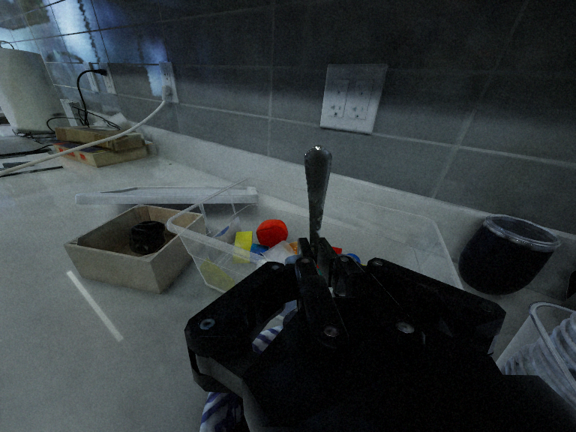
The surface at x=430, y=70 lies at roughly 33.9 cm from the camera.
Of the plastic lid seen at x=120, y=196 and the dark tumbler seen at x=498, y=273, nearest the camera position is the dark tumbler.
The actual distance between the dark tumbler seen at x=498, y=273 and the plastic lid seen at x=120, y=196 is close to 63.9 cm.
Looking through the camera, the flat rectangular box seen at x=103, y=157 is about 70.2 cm away.
The picture puts the surface at x=494, y=199 at a depth of 35.8 cm.
The distance from the camera to the surface at x=547, y=136 is 30.0 cm.
Depth comparison of the surface at x=79, y=371 and the surface at x=306, y=299: the farther is the surface at x=79, y=371.
The distance between the lens and the surface at x=394, y=398 is 3.6 cm.
